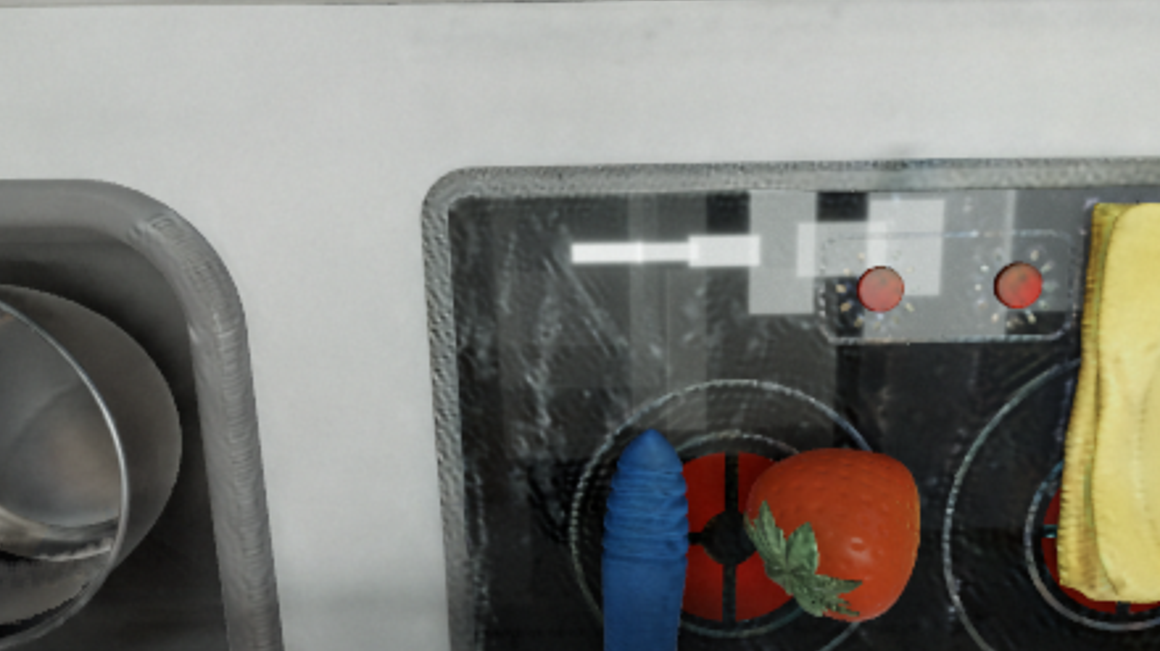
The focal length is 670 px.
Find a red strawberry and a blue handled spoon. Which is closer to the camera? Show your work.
Red strawberry: at (860, 554), depth ≈ 14.4 cm
Blue handled spoon: at (639, 639), depth ≈ 17.5 cm
Depths: 14.4 < 17.5
Closer: red strawberry
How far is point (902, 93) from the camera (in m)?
0.172
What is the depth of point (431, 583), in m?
0.193
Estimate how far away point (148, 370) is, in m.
0.220
